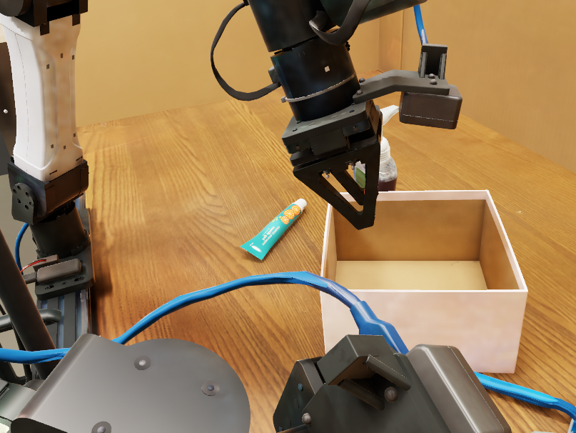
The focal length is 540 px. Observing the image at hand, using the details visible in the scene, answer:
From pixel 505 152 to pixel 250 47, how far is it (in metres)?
0.632

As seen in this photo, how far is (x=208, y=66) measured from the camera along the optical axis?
124.9 centimetres

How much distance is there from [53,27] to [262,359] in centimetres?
39.4

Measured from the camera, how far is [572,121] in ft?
2.750

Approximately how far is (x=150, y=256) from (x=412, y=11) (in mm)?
806

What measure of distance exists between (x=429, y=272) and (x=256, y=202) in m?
0.311

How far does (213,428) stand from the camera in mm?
166

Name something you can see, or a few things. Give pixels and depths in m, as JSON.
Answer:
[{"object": "blue razor", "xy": [520, 390], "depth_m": 0.493}]

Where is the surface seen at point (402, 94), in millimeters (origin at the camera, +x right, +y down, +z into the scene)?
(86, -91, 402)

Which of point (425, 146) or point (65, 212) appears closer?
point (65, 212)

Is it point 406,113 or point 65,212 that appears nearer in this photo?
point 406,113

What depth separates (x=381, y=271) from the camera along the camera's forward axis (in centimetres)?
67.9

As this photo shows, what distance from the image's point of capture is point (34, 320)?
49.5cm

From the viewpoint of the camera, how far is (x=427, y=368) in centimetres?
20.1

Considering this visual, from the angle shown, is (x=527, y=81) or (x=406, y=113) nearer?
(x=406, y=113)

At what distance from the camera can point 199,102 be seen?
1291 mm

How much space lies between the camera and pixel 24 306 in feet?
1.587

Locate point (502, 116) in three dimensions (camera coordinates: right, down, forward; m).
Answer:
(0.394, -0.183, 0.990)
